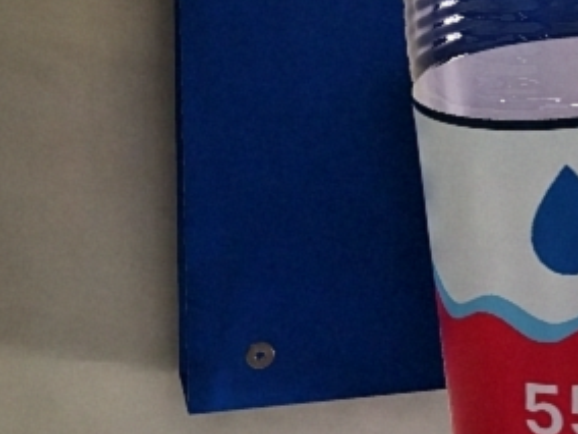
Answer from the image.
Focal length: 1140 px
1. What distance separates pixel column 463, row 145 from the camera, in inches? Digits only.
8.5
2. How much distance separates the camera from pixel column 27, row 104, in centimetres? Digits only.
26.3
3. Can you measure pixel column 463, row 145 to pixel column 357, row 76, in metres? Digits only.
0.047
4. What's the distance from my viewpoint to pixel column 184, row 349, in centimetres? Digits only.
29.1
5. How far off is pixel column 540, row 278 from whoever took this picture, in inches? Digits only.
8.6
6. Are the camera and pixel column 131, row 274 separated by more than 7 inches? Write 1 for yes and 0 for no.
1
